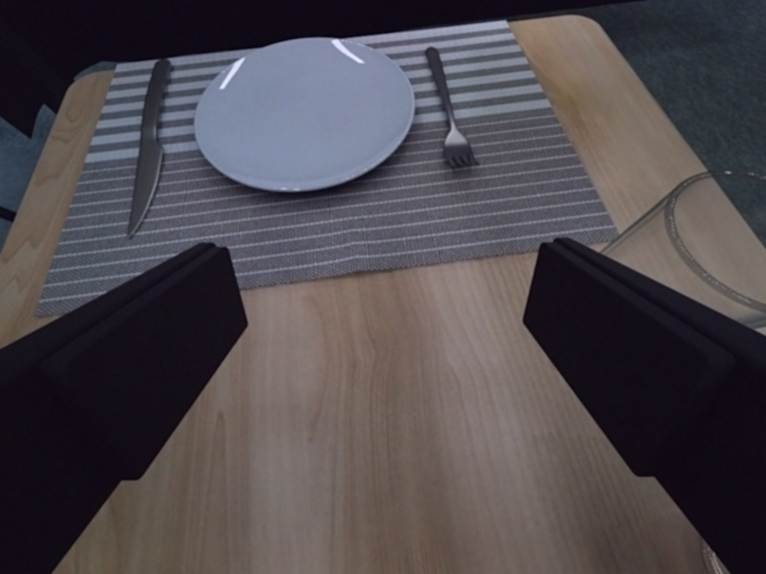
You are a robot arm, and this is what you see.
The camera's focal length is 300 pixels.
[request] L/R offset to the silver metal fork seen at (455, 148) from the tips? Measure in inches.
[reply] Right: 2.6 inches
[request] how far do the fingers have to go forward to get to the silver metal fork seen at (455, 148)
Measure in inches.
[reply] 9.2 inches
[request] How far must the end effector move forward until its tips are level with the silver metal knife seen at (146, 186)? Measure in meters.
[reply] 0.211 meters
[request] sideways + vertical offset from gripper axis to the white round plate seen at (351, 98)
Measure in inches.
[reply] Left: 1.3 inches; up: 2.5 inches
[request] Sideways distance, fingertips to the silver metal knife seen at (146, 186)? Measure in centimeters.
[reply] Left: 21.1 centimeters
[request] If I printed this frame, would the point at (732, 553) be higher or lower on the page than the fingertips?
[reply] Lower
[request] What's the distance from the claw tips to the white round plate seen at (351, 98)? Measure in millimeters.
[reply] 290 millimeters
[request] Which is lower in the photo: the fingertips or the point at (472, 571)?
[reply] The point at (472, 571)
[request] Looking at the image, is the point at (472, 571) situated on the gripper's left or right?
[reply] Right
